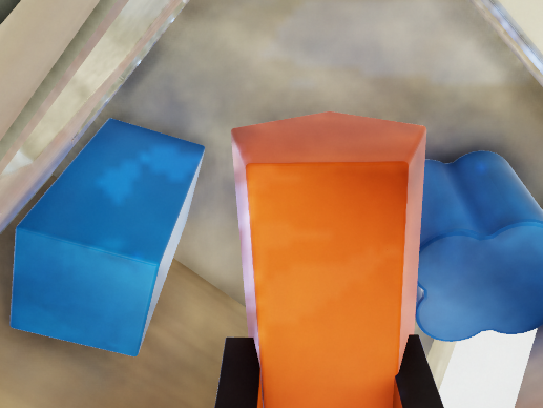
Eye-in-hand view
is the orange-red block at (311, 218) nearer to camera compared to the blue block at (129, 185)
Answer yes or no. yes
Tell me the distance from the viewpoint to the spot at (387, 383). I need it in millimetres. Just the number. 101
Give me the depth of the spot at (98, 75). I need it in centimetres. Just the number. 7.3
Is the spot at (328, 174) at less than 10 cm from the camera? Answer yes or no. yes
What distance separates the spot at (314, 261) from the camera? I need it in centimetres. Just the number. 9.3
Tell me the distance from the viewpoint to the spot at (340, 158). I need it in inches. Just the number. 3.4
